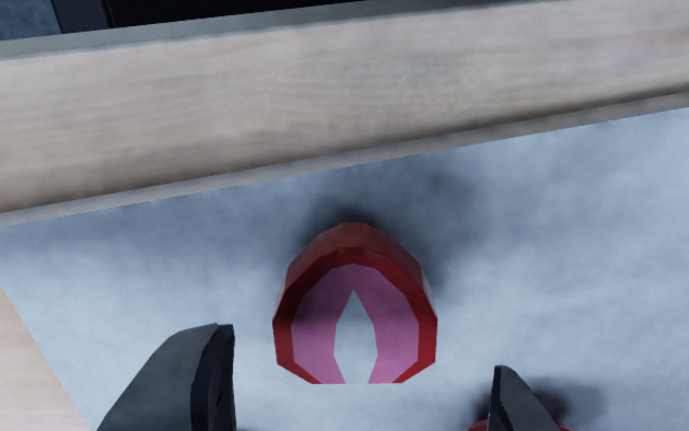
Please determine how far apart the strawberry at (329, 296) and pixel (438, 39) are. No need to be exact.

6 cm

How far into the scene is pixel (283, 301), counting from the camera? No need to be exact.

15 cm

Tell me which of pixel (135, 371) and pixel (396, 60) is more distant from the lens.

pixel (135, 371)

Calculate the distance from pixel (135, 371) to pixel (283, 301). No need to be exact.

7 cm

